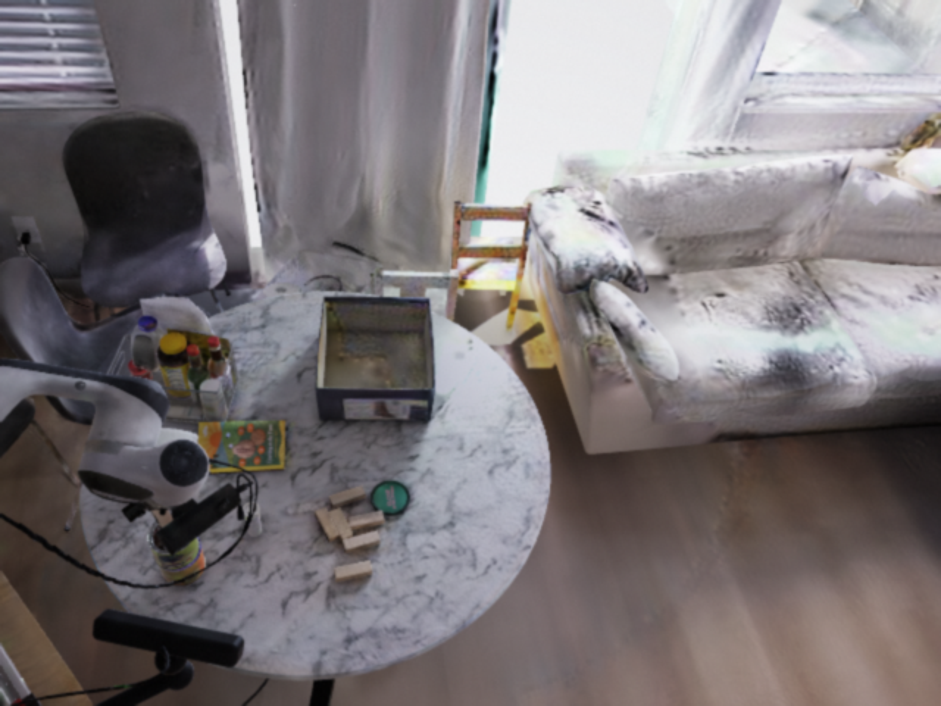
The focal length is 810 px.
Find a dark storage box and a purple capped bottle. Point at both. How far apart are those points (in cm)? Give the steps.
Dark storage box: pixel (360, 346), depth ~ 207.9 cm
Purple capped bottle: pixel (138, 347), depth ~ 184.0 cm
Difference in the image plane ~ 47.0 cm
Depth difference = 207.9 - 184.0 = 23.9 cm
Straight-line distance = sqrt(difference in the image plane**2 + depth difference**2) = sqrt(47.0**2 + 23.9**2) = 52.7 cm
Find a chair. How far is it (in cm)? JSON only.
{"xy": [125, 212], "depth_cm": 272.6}
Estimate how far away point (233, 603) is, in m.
1.589
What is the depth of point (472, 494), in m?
1.811
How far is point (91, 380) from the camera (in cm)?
118.4
